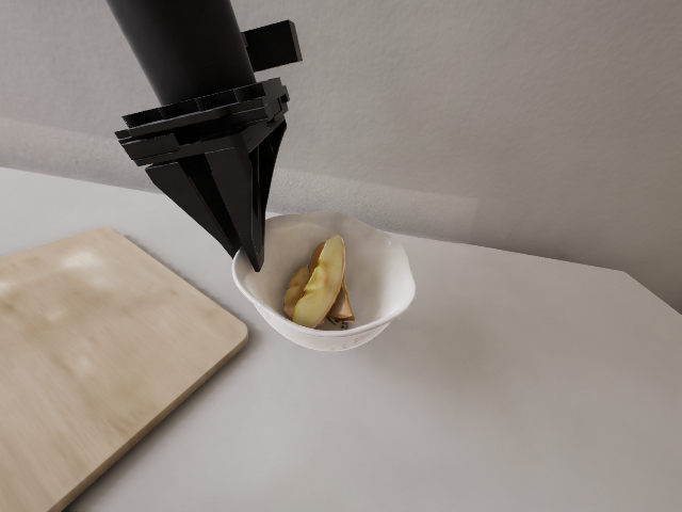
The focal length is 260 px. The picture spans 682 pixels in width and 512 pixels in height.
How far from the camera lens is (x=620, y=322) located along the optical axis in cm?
35.9

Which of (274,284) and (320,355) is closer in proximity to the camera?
(274,284)

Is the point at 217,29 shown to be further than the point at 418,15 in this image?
No

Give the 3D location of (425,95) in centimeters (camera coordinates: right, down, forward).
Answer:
(10.1, -19.2, 31.3)

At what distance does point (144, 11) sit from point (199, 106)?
0.138ft

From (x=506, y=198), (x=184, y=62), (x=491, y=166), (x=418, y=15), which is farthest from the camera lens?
(x=506, y=198)

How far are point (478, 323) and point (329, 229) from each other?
0.210m

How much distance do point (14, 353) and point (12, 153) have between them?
340 mm

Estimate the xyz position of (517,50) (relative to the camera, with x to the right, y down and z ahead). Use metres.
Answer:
(0.194, -0.226, 0.288)

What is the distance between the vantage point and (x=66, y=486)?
13.4 cm

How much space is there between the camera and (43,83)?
0.300m

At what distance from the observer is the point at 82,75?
29.5 centimetres

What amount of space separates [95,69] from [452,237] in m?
0.516

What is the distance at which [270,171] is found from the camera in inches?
7.39

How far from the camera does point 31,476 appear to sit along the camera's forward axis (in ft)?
0.440

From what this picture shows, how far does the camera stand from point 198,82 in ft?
0.434

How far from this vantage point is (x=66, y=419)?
0.154 metres

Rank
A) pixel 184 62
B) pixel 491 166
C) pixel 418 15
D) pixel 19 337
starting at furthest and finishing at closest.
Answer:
pixel 491 166 > pixel 418 15 > pixel 19 337 > pixel 184 62

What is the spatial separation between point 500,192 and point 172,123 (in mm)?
417

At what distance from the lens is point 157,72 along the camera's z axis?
0.427 ft

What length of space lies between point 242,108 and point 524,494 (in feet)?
0.972

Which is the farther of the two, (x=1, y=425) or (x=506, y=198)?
(x=506, y=198)

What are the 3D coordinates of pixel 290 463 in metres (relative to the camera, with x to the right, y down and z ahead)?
(-0.032, 0.133, 0.167)
